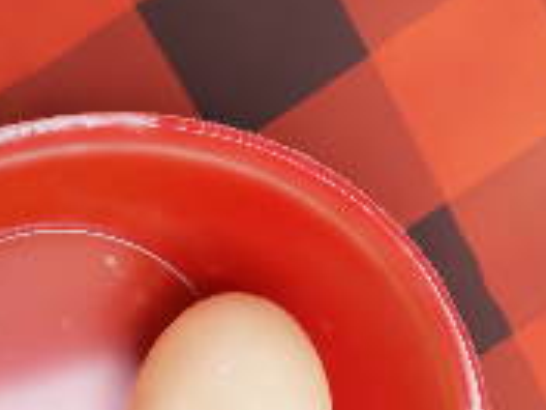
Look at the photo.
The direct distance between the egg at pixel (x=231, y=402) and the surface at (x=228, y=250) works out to 4 centimeters.
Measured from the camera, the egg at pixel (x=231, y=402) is 27 centimeters away.
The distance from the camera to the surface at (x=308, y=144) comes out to 31 centimeters.
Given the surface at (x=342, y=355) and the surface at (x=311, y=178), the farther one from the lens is the surface at (x=342, y=355).
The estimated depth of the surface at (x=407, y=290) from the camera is 27 centimeters.
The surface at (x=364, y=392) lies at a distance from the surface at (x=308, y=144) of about 6 centimeters.
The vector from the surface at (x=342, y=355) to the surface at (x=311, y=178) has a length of 7 centimeters.
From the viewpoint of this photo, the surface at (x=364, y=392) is 30 centimeters away.
